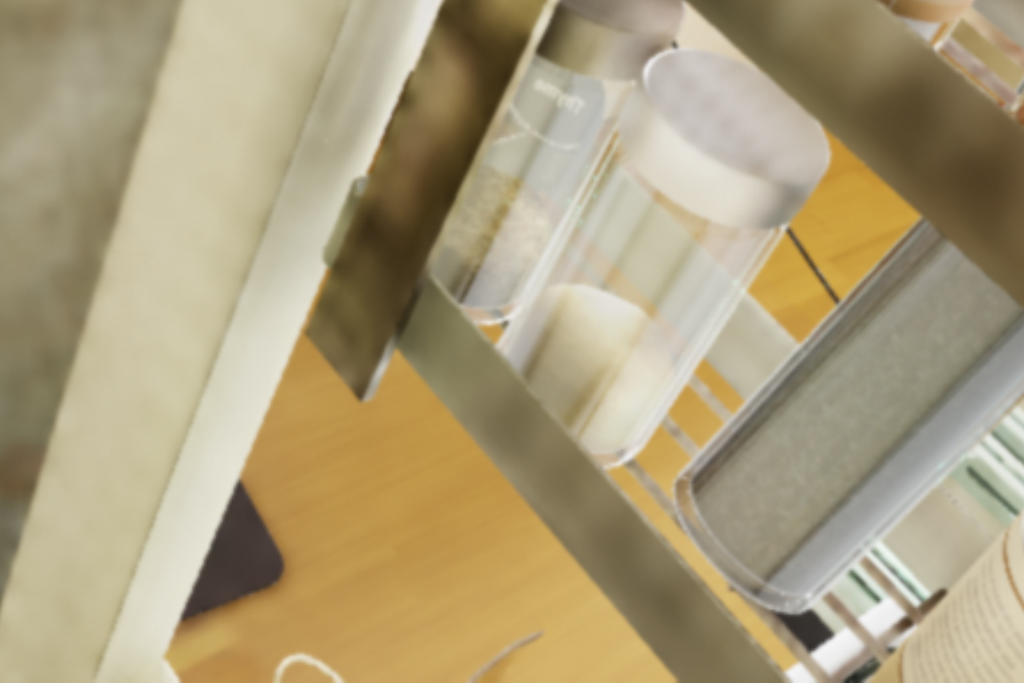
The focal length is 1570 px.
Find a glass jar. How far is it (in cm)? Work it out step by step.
Position in the image: (812, 480)
Edge pixels: (787, 360), (927, 492)
Span in the image = sqrt((927 - 787)**2 + (492 - 360)**2) = 192 px
True span ~ 3.9 cm
Distance = focal length * true span / span in the image = 1570 * 3.9 / 192 = 31.9 cm
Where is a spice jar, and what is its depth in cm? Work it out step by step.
Position in the image: (688, 186)
Edge pixels: (575, 198), (735, 304)
Span in the image = sqrt((735 - 575)**2 + (304 - 198)**2) = 192 px
True span ~ 4.1 cm
Distance = focal length * true span / span in the image = 1570 * 4.1 / 192 = 33.5 cm
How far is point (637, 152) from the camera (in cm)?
31.6
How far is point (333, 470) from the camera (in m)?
2.20
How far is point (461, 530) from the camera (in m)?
2.20
